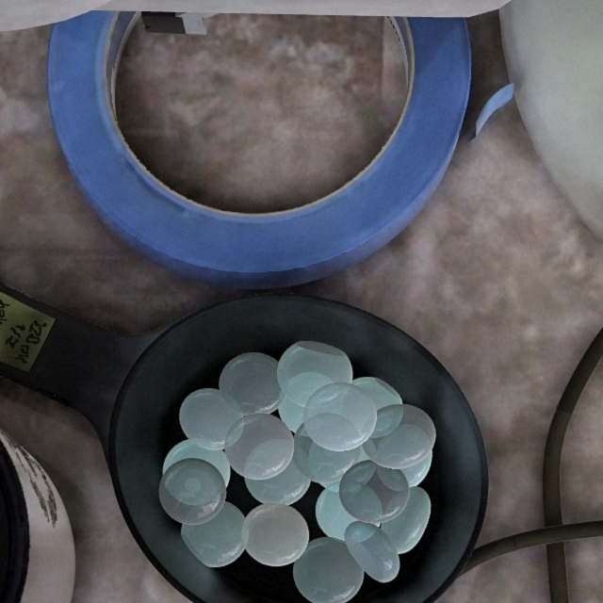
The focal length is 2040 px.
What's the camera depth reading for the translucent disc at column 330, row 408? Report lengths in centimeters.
about 50.1 cm

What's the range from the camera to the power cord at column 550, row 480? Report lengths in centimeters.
about 51.9 cm

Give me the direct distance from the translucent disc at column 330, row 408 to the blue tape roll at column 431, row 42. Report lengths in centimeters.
about 9.8 cm

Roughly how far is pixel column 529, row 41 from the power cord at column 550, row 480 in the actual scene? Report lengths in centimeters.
about 11.3 cm

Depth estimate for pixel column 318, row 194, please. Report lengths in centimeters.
about 53.8 cm

